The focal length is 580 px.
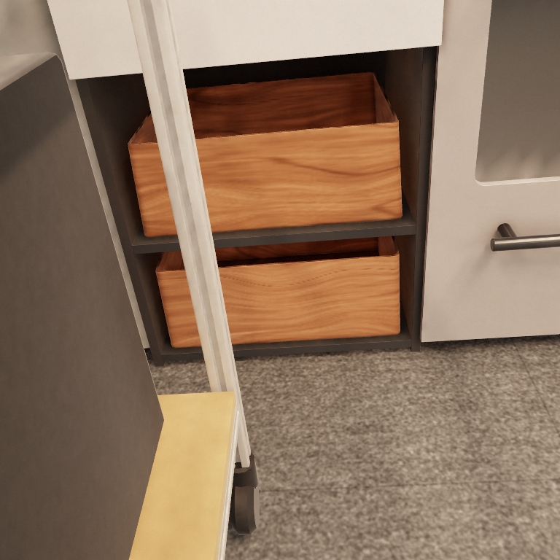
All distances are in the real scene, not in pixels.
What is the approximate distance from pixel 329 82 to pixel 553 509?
563 mm

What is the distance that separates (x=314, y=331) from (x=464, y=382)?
0.188 m

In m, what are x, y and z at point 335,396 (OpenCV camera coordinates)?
(0.065, 0.137, 0.680)

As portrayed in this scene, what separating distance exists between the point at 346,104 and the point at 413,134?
200 millimetres

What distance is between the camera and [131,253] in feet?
2.168

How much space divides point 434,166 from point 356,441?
0.986 feet

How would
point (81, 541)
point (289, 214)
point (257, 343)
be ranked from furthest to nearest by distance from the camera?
point (257, 343)
point (289, 214)
point (81, 541)

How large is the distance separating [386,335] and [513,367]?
155mm

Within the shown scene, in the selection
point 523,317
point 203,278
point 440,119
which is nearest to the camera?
point 203,278

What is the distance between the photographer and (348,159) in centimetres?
60.7

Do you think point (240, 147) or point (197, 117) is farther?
point (197, 117)

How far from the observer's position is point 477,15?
0.509 metres

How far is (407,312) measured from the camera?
73.6 centimetres

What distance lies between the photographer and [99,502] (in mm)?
302

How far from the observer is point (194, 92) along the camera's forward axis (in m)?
0.780

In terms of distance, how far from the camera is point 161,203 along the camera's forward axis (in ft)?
2.098

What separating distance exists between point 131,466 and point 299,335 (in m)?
0.398

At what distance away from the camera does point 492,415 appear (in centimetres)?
63.2

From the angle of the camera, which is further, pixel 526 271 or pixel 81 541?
pixel 526 271

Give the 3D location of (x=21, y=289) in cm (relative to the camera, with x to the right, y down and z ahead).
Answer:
(-10.6, 0.4, 23.7)

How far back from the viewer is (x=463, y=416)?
63.5 centimetres

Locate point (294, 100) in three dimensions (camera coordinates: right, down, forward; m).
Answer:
(0.020, -0.243, 0.783)

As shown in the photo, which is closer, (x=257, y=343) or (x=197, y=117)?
(x=257, y=343)
